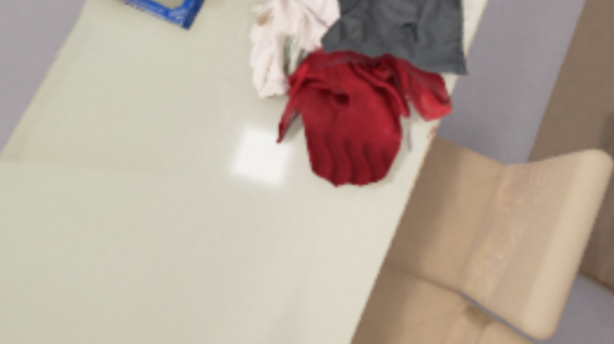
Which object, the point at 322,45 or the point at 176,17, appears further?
the point at 176,17

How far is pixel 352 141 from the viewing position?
3.784 ft

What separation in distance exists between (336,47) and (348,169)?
0.298 metres

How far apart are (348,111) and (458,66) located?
312 mm

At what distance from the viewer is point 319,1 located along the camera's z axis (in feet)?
4.040

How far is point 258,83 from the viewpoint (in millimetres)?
1208

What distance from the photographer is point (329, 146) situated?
3.852 ft

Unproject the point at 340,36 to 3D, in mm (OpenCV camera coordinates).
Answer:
(82, -334, 1167)

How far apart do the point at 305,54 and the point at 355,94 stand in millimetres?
175

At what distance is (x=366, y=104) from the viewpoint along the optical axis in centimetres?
114.1

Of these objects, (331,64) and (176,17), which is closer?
(331,64)

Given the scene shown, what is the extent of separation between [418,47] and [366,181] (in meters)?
0.369

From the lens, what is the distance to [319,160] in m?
1.191

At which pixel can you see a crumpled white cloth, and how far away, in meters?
(282, 47), 1.214 meters

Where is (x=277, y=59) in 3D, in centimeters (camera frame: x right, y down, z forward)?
(-7.1, -28.0, 121.0)

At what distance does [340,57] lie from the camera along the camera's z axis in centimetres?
118.4

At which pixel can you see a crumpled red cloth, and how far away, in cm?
(350, 146), 116.5 cm

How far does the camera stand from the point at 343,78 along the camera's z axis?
3.833 ft
